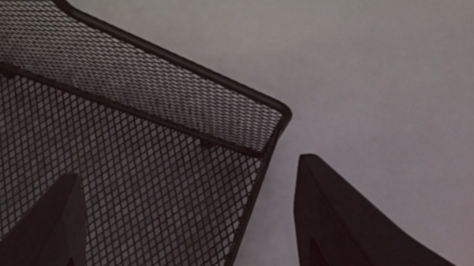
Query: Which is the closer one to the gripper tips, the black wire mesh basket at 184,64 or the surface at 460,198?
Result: the black wire mesh basket
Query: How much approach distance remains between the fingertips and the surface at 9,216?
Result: 0.14m
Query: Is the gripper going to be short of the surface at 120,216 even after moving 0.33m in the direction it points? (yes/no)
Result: no
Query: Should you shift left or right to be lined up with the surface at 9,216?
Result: left
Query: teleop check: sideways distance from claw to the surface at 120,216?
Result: 0.03m left
